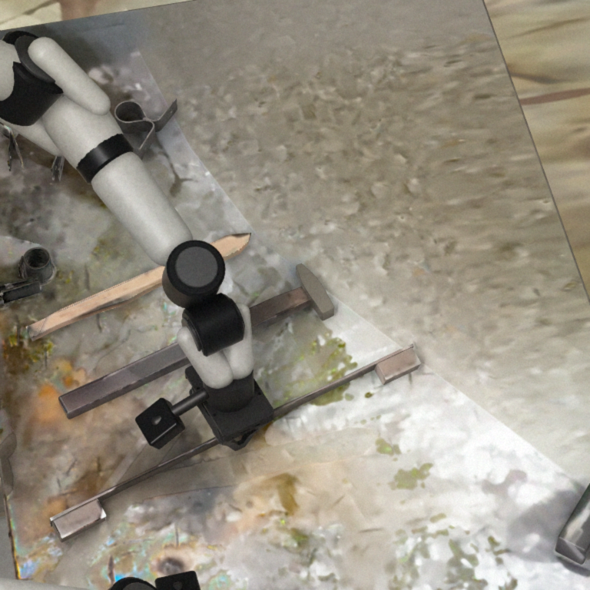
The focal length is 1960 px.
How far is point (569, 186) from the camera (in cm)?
347.7
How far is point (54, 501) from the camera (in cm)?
225.7
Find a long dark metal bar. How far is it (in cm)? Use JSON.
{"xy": [64, 522], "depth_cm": 221.2}
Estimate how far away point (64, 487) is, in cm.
226.7
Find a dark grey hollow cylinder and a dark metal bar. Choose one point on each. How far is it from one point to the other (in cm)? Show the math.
Dark grey hollow cylinder: pixel (40, 259), depth ≈ 243.9 cm
Dark metal bar: pixel (99, 396), depth ≈ 231.6 cm
Difference in the image plane ≈ 18.6 cm
Depth difference = 243.9 − 231.6 = 12.3 cm
Total distance = √(difference in the image plane² + depth difference²) = √(18.6² + 12.3²) = 22.3 cm
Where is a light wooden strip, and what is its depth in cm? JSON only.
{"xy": [106, 302], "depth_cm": 240.1}
